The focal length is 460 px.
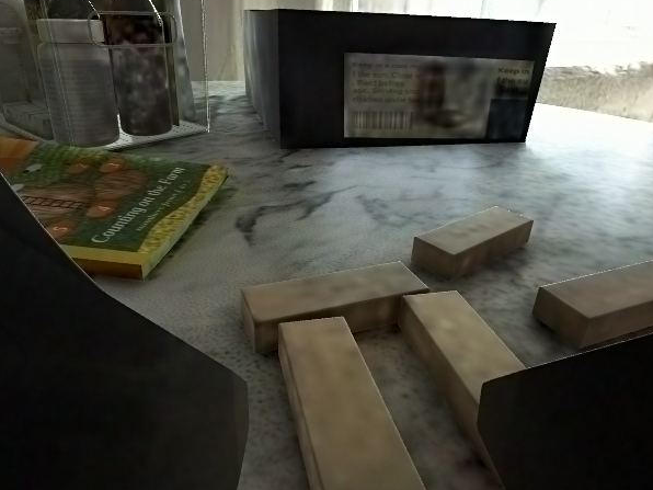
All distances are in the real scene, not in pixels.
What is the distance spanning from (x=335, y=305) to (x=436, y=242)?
0.078 meters

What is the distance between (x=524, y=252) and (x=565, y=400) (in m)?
0.210

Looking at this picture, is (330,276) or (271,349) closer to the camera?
(271,349)

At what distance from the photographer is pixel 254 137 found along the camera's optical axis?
45.8cm

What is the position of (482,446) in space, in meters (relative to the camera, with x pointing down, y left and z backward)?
(0.059, -0.045, -0.137)

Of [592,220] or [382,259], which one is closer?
[382,259]

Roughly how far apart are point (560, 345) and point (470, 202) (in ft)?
0.508

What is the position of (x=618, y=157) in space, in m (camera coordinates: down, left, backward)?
(-0.086, -0.285, -0.453)

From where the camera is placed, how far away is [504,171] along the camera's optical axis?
395 mm

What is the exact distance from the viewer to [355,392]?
14.0 centimetres

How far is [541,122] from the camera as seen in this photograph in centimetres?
58.9

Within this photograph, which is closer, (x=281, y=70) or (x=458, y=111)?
(x=281, y=70)

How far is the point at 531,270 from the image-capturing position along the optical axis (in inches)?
9.60

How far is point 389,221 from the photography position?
0.290m

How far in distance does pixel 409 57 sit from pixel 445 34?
0.039 metres

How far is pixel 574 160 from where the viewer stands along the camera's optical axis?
0.436m

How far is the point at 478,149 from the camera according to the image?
0.455m
